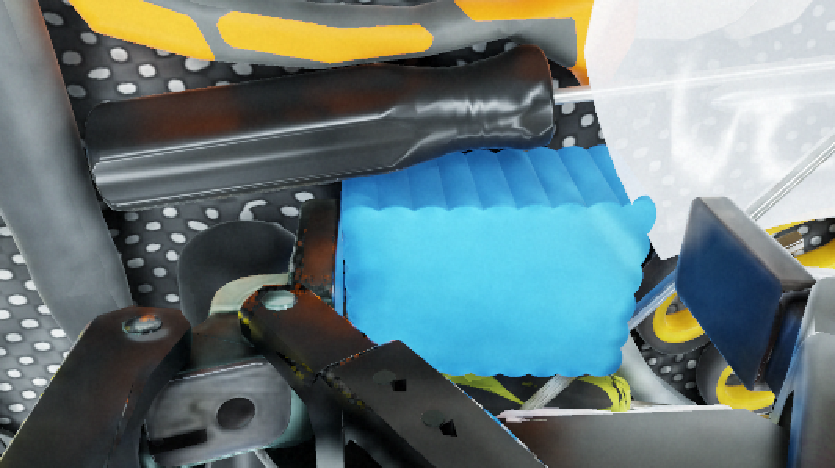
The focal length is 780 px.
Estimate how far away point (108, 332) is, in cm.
10.2
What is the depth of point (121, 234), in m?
0.18
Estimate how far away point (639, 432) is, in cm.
9.1
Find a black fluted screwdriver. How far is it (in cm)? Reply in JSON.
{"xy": [149, 129], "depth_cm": 15.0}
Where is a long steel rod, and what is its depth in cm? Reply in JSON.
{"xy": [769, 199], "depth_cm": 17.1}
